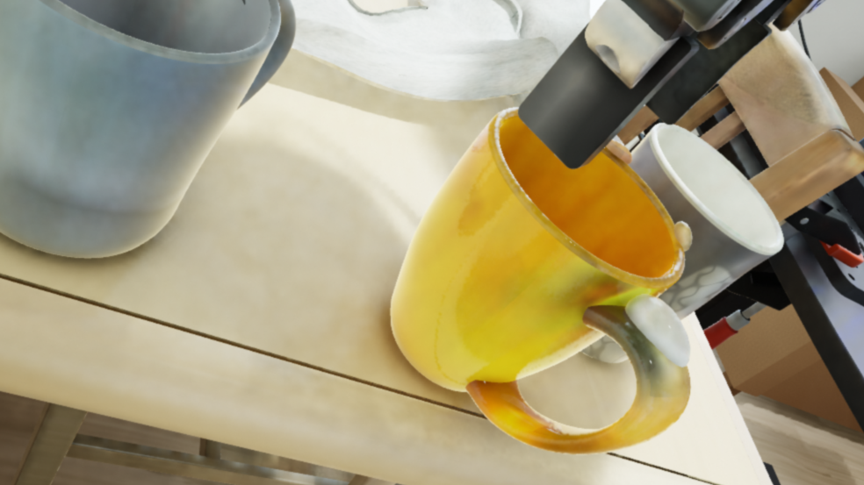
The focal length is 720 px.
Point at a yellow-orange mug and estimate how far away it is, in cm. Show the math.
Position in the image: (492, 241)
Endpoints: (432, 200), (689, 372)
Span in pixels = √((689 - 432)² + (372 - 200)²) = 309 px
Actual span ≈ 10.2 cm
Distance = focal length × actual span / span in pixels = 720 × 10.2 / 309 = 23.8 cm
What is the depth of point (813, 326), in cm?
56.4
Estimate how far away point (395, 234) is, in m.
0.341
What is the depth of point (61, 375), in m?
0.222
